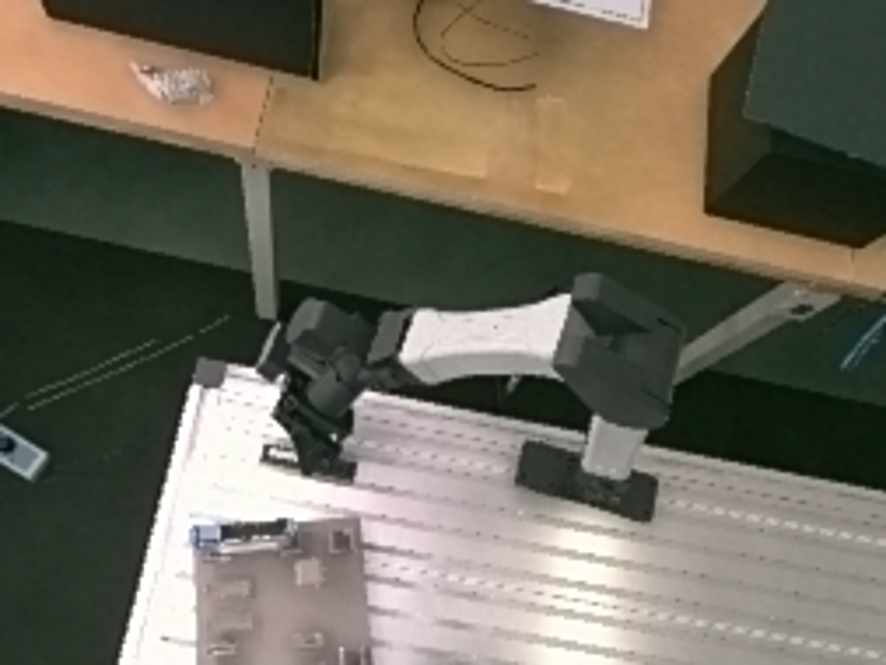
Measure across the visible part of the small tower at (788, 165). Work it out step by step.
Actual size ≈ 40.2 cm
Opposite edges: (707, 87), (871, 244)
Apparent size = √((871 - 707)² + (244 - 87)²) = 227 px
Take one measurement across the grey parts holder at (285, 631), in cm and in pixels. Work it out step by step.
Actual size ≈ 22.0 cm
Opposite edges: (196, 613), (367, 598)
Apparent size = √((367 - 196)² + (613 - 598)²) = 172 px
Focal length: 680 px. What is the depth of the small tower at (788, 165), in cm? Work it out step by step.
Depth = focal length · actual size / apparent size = 680 · 40.2 / 227 = 120.4 cm
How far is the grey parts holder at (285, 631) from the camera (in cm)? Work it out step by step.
Depth = focal length · actual size / apparent size = 680 · 22.0 / 172 = 87.0 cm
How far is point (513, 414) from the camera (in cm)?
185.7
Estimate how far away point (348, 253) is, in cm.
192.1
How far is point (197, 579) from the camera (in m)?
0.875
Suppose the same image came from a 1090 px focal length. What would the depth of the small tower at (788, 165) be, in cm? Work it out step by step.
Depth = focal length · actual size / apparent size = 1090 · 40.2 / 227 = 193.0 cm
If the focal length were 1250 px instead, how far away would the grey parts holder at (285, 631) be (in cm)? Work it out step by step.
Depth = focal length · actual size / apparent size = 1250 · 22.0 / 172 = 159.9 cm
